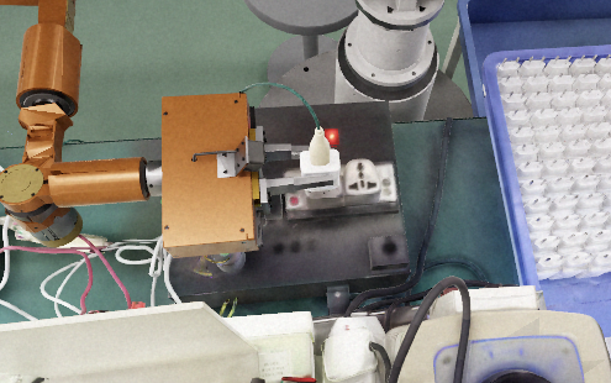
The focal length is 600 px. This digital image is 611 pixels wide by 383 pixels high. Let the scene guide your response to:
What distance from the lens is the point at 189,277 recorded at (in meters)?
0.74

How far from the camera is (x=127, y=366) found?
54.7cm

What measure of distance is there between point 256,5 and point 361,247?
772mm

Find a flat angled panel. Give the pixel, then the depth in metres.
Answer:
(162, 366), 0.562 metres

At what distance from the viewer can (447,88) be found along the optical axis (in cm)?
138.6

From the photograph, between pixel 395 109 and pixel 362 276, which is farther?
pixel 395 109

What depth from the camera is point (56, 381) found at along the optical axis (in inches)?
22.16

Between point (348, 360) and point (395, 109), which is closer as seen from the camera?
point (348, 360)

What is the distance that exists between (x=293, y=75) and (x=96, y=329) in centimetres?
111.4

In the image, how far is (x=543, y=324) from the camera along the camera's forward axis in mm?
515

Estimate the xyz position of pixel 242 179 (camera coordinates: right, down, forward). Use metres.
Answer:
(-0.058, -0.011, 0.604)

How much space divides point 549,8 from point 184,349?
3.039 feet

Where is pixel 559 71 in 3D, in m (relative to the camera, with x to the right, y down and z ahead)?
(0.379, -0.180, 0.853)

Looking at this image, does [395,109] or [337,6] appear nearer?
[395,109]

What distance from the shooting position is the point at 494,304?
542mm

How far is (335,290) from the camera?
759 millimetres

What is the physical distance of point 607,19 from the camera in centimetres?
110.3

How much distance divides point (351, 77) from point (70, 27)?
1.253ft
